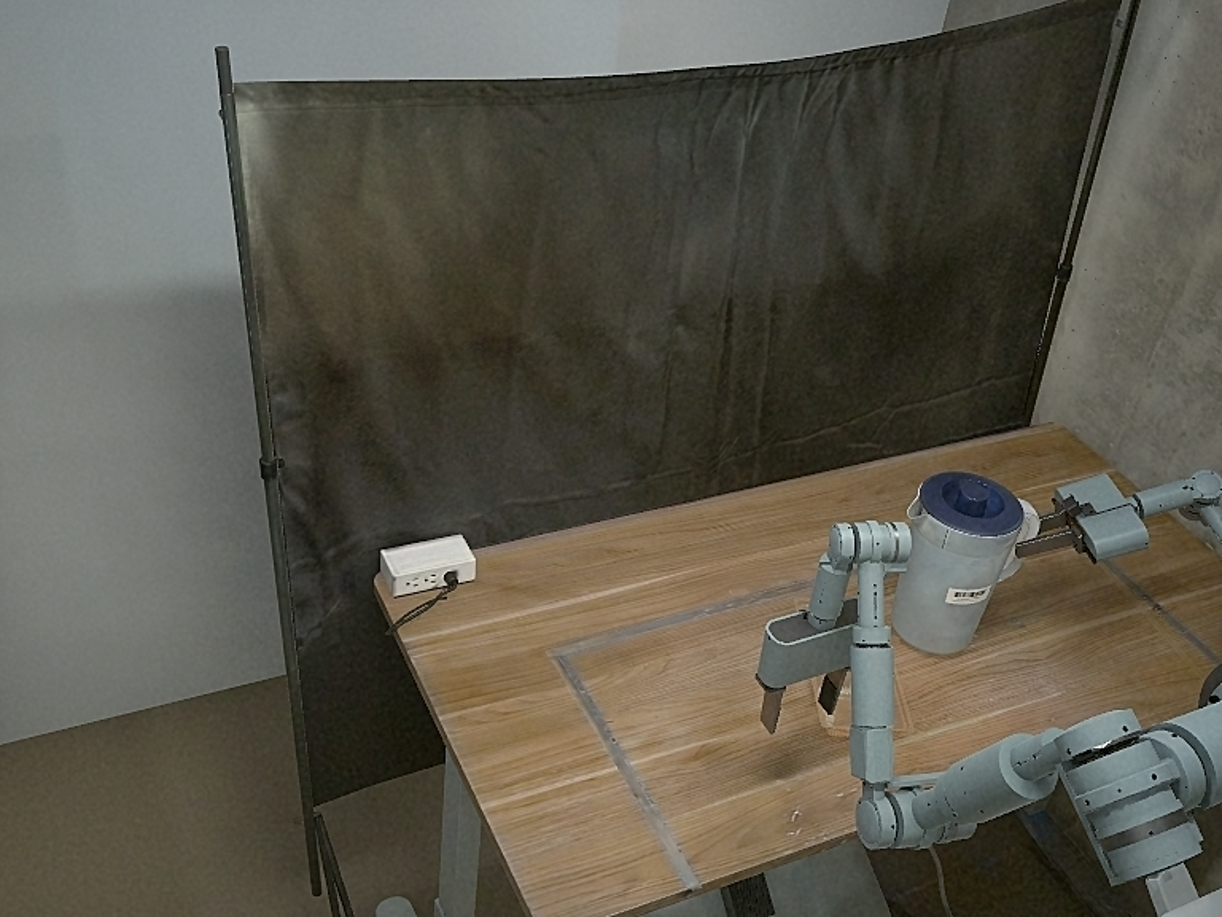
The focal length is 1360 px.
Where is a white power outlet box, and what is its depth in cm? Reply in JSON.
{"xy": [403, 577], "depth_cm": 216.8}
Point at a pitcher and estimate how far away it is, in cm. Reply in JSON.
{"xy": [971, 573], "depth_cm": 207.6}
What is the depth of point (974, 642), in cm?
224.9
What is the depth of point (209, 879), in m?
2.741
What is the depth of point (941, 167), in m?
2.293
